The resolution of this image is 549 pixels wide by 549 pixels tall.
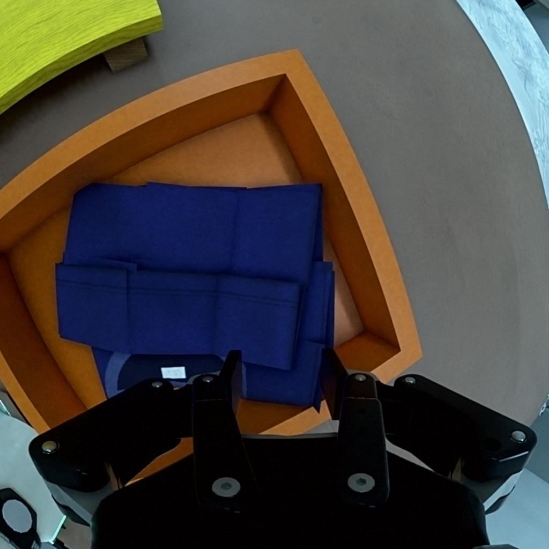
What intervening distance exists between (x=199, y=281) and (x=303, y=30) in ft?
1.020

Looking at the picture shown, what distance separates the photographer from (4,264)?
0.615 ft

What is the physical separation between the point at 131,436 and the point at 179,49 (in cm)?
32.8

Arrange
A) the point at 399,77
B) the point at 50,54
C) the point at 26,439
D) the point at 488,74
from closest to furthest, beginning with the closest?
1. the point at 50,54
2. the point at 26,439
3. the point at 399,77
4. the point at 488,74

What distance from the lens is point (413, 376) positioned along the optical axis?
0.092 metres

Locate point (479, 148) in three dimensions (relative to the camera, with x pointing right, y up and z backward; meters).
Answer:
(0.310, 0.191, -0.310)

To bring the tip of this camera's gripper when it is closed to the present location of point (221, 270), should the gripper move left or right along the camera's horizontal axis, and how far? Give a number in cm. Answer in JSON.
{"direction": "left", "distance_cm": 4.9}

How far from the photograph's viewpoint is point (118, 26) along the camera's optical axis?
132mm

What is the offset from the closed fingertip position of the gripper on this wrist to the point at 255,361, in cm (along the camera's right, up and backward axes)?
(-2.0, -2.4, -8.1)

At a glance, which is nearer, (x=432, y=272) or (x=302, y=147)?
(x=302, y=147)

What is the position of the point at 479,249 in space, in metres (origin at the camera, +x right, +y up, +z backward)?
(0.296, 0.036, -0.324)

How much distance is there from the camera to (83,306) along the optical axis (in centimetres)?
19.9

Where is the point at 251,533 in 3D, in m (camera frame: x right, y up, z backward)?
(-0.004, -0.046, -0.034)

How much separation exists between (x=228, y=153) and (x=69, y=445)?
244 mm

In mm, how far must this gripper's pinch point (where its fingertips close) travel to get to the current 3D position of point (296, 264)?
96

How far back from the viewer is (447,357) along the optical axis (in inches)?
13.02

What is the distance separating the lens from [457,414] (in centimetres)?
6.4

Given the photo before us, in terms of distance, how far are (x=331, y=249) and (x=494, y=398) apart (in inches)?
18.68

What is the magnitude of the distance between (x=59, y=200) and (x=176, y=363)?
0.599 ft

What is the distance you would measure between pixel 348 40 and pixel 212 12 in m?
0.169

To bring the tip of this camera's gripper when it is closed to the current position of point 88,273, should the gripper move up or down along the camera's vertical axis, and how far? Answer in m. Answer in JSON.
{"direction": "up", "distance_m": 0.049}

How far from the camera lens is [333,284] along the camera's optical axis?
8.38 inches

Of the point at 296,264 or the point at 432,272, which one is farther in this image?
the point at 432,272

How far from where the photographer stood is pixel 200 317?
0.227 metres

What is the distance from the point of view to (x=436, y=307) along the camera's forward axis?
31.3 cm

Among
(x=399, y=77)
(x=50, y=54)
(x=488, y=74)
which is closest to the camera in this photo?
(x=50, y=54)
